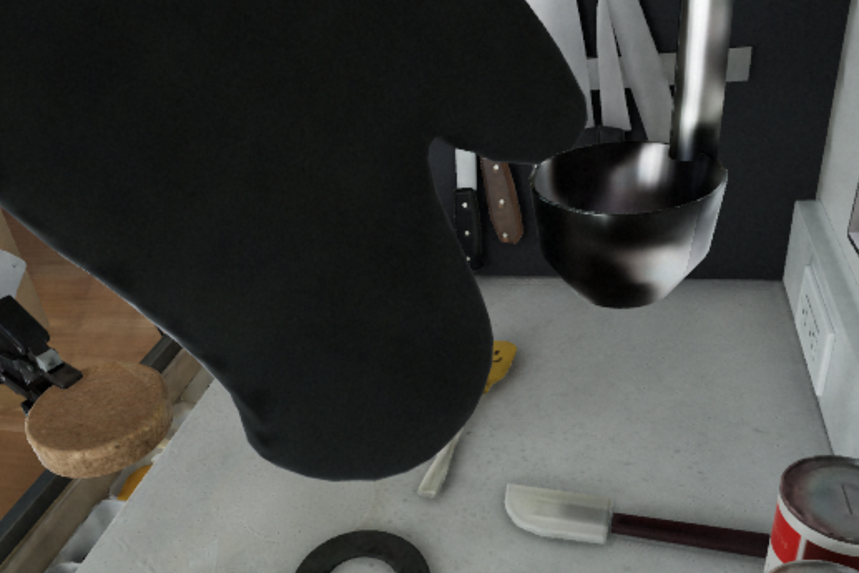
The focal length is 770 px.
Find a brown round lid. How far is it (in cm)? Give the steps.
Location: (92, 426)
Edges: (38, 455), (166, 384)
Apparent size = √((166 - 38)² + (455 - 384)²) = 146 px
Physical size ≈ 11.3 cm
Distance = focal length · physical size / apparent size = 770 · 11.3 / 146 = 59.6 cm
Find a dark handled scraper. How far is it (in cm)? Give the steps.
Location: (532, 507)
Edges: (505, 506), (609, 521)
Apparent size = √((609 - 505)² + (521 - 506)²) = 105 px
Physical size ≈ 8.5 cm
Distance = focal length · physical size / apparent size = 770 · 8.5 / 105 = 62.3 cm
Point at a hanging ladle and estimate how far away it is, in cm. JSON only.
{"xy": [618, 235], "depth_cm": 17.8}
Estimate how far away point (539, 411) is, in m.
0.772
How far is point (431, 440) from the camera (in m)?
0.301
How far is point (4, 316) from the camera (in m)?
0.680
